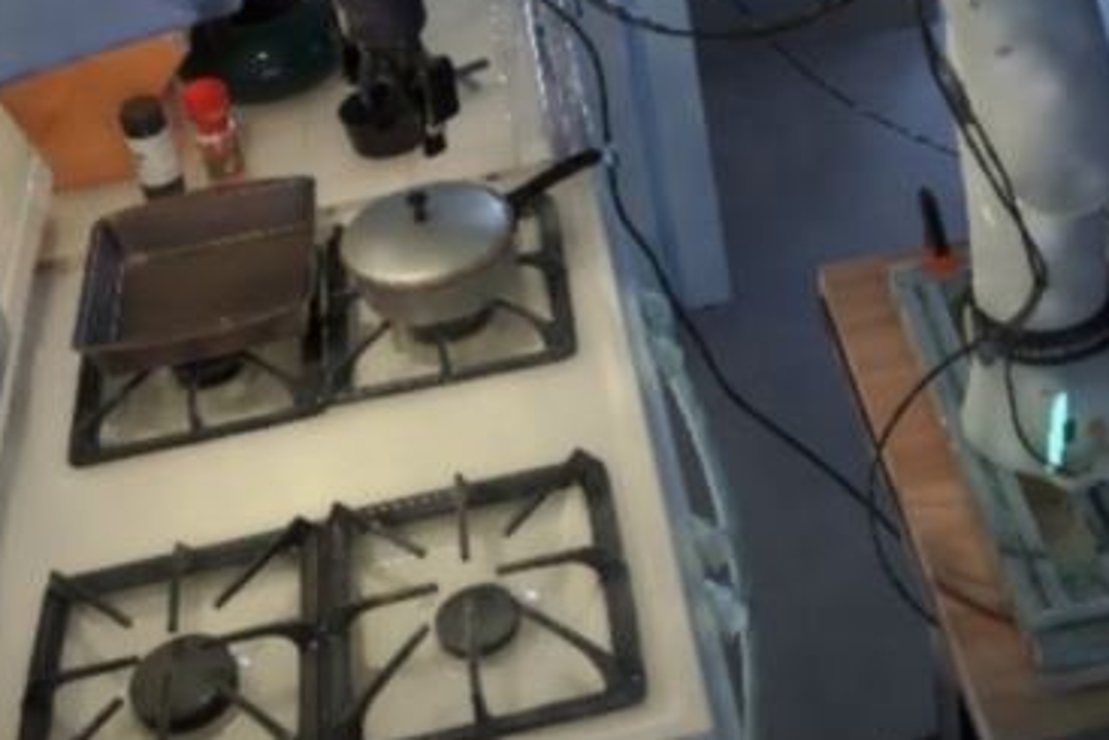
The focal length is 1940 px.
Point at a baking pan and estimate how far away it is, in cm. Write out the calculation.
Pixel: (216, 255)
Endpoints: (79, 298), (314, 251)
Span in the image = sqrt((314 - 79)^2 + (298 - 251)^2) = 240 px
Physical span ≈ 21.6 cm
Depth = focal length * physical span / span in the image = 1940 * 21.6 / 240 = 174.6 cm
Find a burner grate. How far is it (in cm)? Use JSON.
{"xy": [548, 264], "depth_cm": 184.3}
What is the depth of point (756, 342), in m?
3.18
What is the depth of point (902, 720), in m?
2.50
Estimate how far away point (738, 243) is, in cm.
341.4
